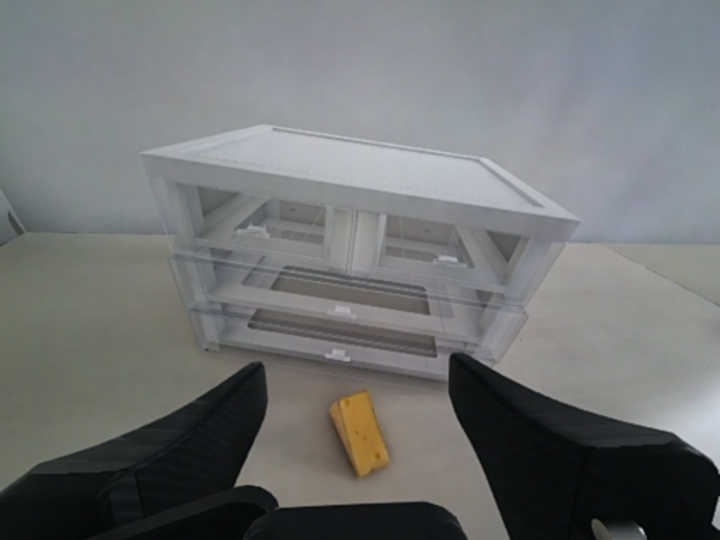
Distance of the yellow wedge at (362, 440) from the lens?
258 mm
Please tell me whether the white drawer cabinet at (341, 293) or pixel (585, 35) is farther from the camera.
Pixel (585, 35)
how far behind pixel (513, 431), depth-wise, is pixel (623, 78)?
501 mm
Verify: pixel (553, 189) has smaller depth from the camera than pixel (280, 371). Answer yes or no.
No
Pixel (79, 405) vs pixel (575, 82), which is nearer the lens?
Pixel (79, 405)
